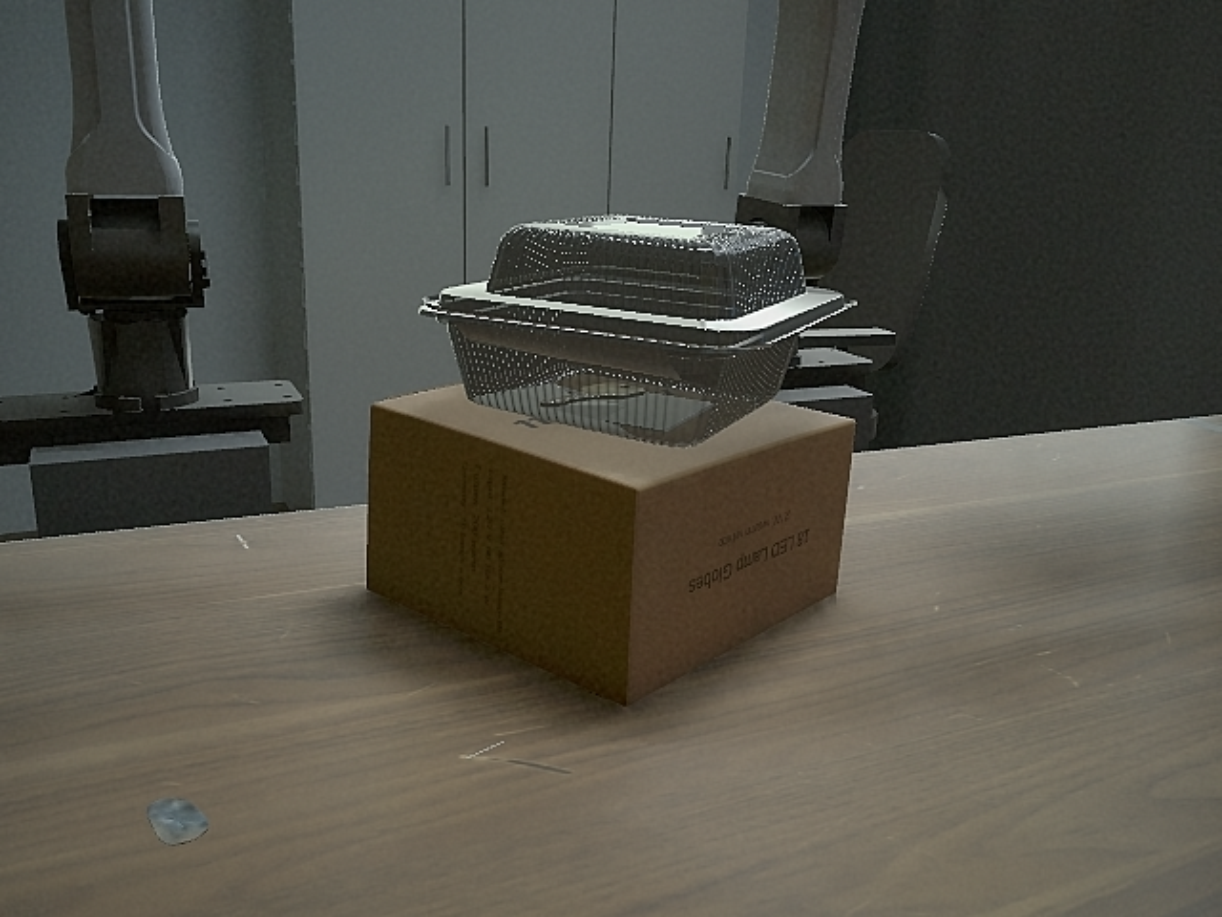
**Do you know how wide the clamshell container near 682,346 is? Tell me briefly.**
I'd put it at 16.0cm.

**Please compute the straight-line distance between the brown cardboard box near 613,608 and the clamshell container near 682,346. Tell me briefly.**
Somewhere around 9.6cm.

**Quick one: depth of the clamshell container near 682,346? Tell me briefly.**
The clamshell container near 682,346 sits about 37.4cm away.

